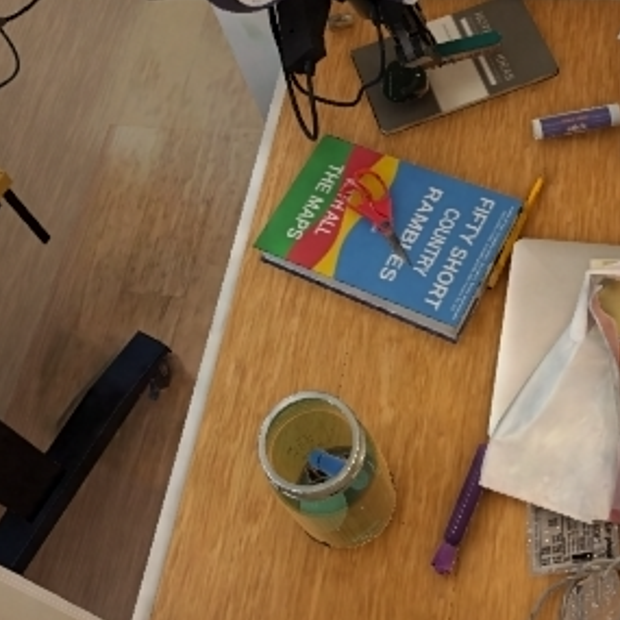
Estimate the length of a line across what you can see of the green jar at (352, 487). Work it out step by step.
Physical size ~ 9.2 cm
Edge pixels: (298, 523), (388, 465)
Apparent size = sqrt((388 - 298)**2 + (523 - 465)**2) = 107 px
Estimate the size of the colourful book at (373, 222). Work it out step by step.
Physical size ~ 23.8 cm
Edge pixels: (289, 187), (491, 273)
Apparent size = sqrt((491 - 289)**2 + (273 - 187)**2) = 220 px
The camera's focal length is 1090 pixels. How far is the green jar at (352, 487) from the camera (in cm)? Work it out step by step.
Depth = focal length * physical size / apparent size = 1090 * 9.2 / 107 = 93.7 cm
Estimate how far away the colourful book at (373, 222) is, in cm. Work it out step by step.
Depth = focal length * physical size / apparent size = 1090 * 23.8 / 220 = 117.9 cm
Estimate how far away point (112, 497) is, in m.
1.862
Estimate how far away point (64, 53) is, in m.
2.454
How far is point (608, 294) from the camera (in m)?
1.042
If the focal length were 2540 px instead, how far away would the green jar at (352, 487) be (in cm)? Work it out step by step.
Depth = focal length * physical size / apparent size = 2540 * 9.2 / 107 = 218.4 cm
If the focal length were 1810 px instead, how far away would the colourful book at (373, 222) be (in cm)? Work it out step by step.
Depth = focal length * physical size / apparent size = 1810 * 23.8 / 220 = 195.8 cm
